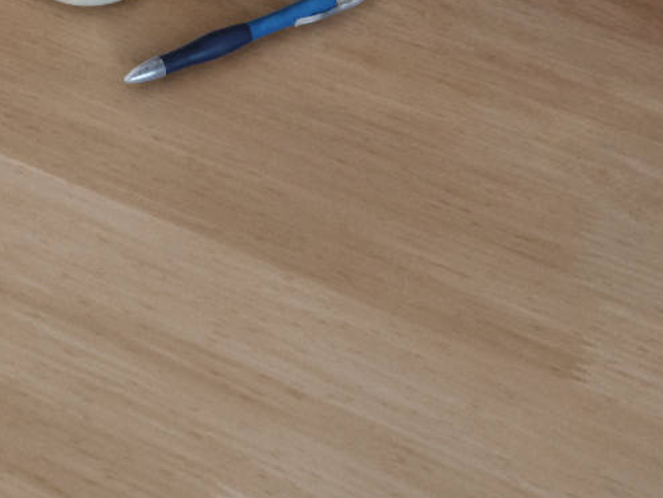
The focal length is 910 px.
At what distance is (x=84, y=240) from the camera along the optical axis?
355 millimetres

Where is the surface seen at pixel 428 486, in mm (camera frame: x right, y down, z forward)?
(33, 82, 323)

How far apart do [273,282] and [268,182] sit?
0.160ft

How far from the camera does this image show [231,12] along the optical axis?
434 millimetres

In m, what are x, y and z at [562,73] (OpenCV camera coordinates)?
(0.107, -0.082, 0.439)

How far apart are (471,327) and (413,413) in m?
0.044

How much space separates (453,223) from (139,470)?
163mm

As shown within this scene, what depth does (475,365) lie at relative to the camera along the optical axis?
1.150ft

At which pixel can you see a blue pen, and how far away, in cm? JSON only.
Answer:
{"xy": [218, 46], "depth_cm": 40.6}

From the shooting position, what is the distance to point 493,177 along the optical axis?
400 millimetres

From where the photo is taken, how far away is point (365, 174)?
39.2cm

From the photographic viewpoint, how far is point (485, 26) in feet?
1.477

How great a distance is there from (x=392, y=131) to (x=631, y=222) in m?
0.106

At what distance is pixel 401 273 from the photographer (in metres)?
0.368

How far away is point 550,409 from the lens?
34.5 centimetres
